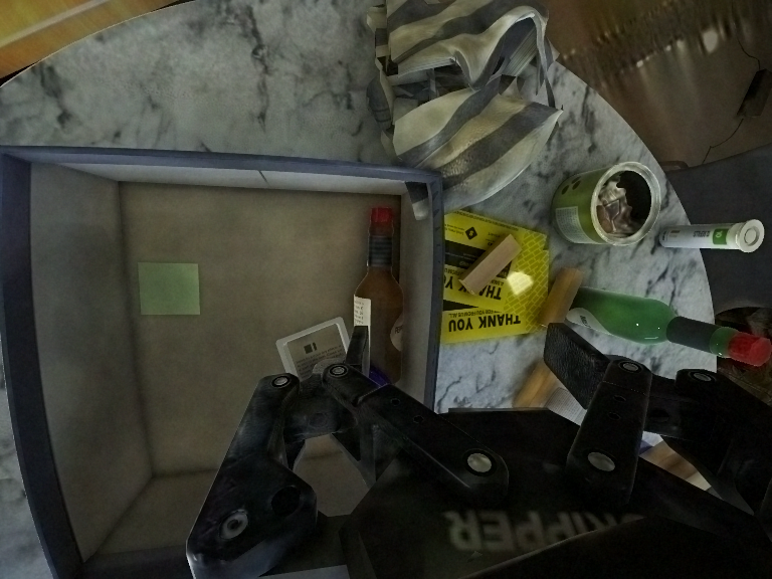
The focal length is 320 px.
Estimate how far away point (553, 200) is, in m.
0.384
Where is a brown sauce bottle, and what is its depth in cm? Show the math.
Pixel: (382, 290)
Edge pixels: (378, 221), (378, 368)
Apparent size = 368 − 221 = 147 px
Actual size ≈ 14.4 cm
Distance = focal length × actual size / apparent size = 320 × 14.4 / 147 = 31.3 cm
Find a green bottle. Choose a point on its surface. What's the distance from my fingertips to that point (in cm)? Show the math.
Where the fingertips would meet: at (452, 329), depth ≈ 17.0 cm
Green bottle: at (628, 316), depth ≈ 32.8 cm
Forward = object depth − fingertip depth = 32.8 − 17.0 = 15.8 cm
Right of the fingertips ≈ 21.2 cm
Down from the fingertips ≈ 0.6 cm
Total distance = √(forward² + right² + down²) = √(15.8² + 21.2² + 0.6²) = 26.4 cm
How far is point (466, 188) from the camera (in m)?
0.262
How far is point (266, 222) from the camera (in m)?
0.324
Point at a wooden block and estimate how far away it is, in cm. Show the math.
Pixel: (480, 267)
Edge pixels: (465, 288), (514, 239)
Apparent size = √((514 − 465)² + (288 − 239)²) = 69 px
Actual size ≈ 7.8 cm
Distance = focal length × actual size / apparent size = 320 × 7.8 / 69 = 36.2 cm
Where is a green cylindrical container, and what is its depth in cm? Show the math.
Pixel: (611, 188)
Edge pixels: (597, 170), (615, 245)
Apparent size = √((615 − 597)² + (245 − 170)²) = 77 px
Actual size ≈ 8.2 cm
Distance = focal length × actual size / apparent size = 320 × 8.2 / 77 = 34.1 cm
